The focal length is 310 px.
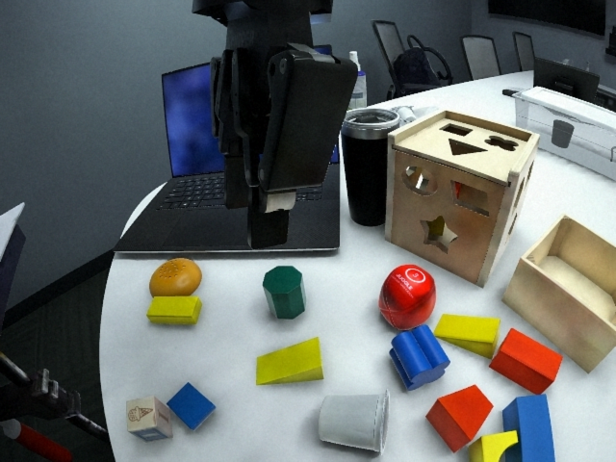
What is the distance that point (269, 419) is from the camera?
0.221 metres

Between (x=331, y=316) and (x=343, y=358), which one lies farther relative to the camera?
(x=331, y=316)

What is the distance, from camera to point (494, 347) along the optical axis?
233mm

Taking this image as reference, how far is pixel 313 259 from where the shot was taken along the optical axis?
0.373m

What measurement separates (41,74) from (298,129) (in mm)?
1562

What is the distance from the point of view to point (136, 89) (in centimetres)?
122.4

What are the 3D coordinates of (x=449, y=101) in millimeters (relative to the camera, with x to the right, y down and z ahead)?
(473, -434, 903)

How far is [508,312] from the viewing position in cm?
26.9

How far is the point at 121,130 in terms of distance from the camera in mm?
1270

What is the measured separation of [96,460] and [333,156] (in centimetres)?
120.5

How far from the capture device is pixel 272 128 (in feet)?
0.364

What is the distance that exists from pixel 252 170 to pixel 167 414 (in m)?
0.228

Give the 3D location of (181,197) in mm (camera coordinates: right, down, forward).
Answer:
(-222, -58, 511)

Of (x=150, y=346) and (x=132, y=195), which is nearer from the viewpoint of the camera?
(x=150, y=346)

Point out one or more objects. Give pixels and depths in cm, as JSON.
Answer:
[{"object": "red block", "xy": [465, 416], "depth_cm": 16.7}, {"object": "yellow arch block", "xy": [490, 448], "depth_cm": 15.0}, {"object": "wooden shape sorter cube", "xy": [470, 225], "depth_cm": 27.9}, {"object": "wooden box", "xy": [581, 265], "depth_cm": 27.7}, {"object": "blue block", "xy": [426, 355], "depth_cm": 21.8}, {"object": "wooden alphabet block", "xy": [155, 427], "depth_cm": 19.0}]

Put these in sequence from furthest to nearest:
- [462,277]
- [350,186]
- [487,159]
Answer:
[350,186] → [462,277] → [487,159]

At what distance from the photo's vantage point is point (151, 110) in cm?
132.3

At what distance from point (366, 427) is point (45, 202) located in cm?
167.1
